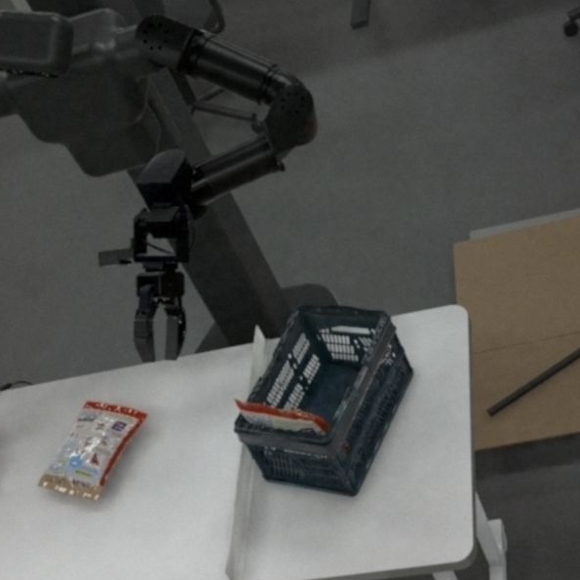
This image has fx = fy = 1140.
How far is the dark blue-grey crate near column 374, row 399 away from the snack bag near column 276, row 418? Round it.
Answer: ~21 cm
i need the depth for the white divider strip near column 237, row 533
Round it.
Answer: ~203 cm
For this image, determine the depth of the snack bag near column 276, row 418. Round it.
Answer: ~197 cm
How far do you reckon the white divider strip near column 237, row 533 is from the spot at column 487, row 480? Round it.
Answer: ~104 cm
How far does the camera sit from the dark blue-grey crate near column 374, row 399? Round it.
Answer: ~207 cm
Quick check: how far is the spot at column 437, row 216 from the spot at column 229, row 276? Round it.
Answer: ~108 cm
